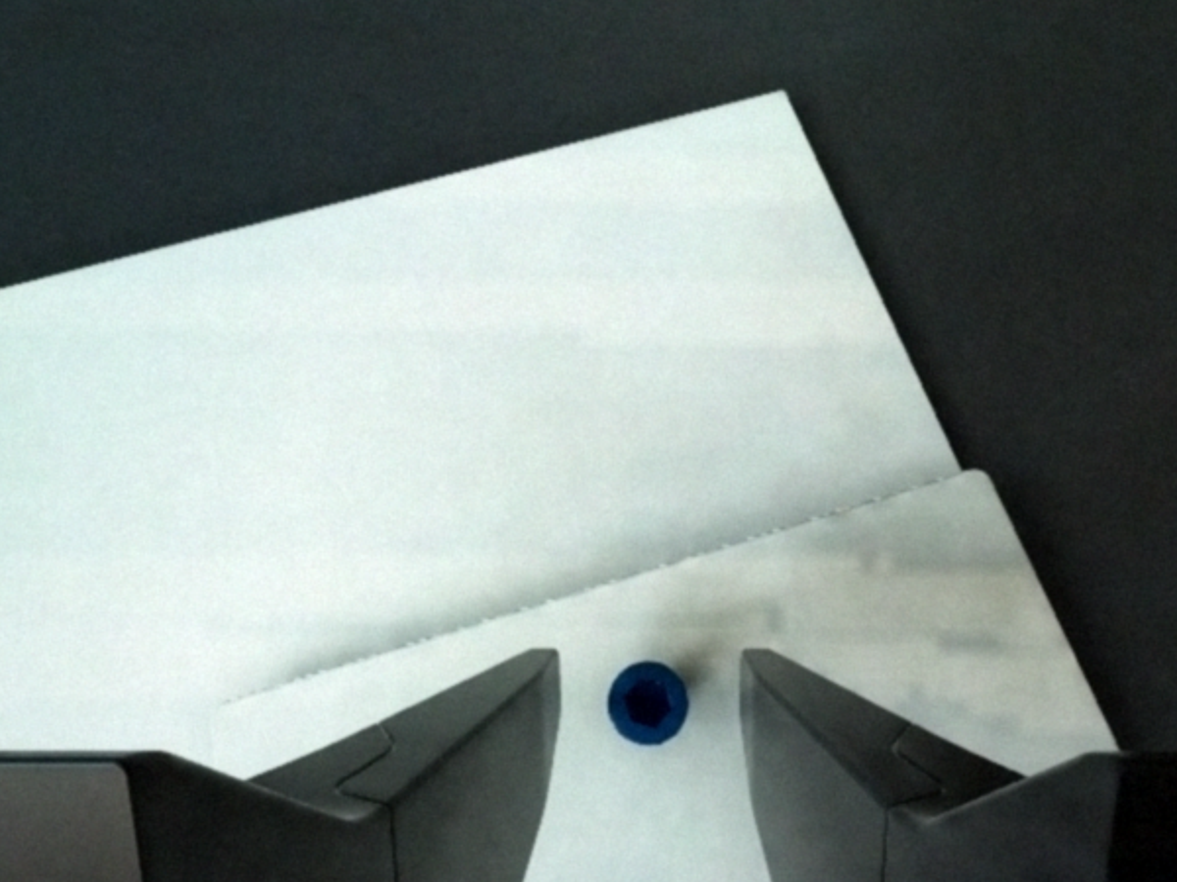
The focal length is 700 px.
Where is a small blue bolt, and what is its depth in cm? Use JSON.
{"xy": [660, 692], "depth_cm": 11.4}
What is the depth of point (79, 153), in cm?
18.4
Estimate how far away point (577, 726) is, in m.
0.122
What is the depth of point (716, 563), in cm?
13.0
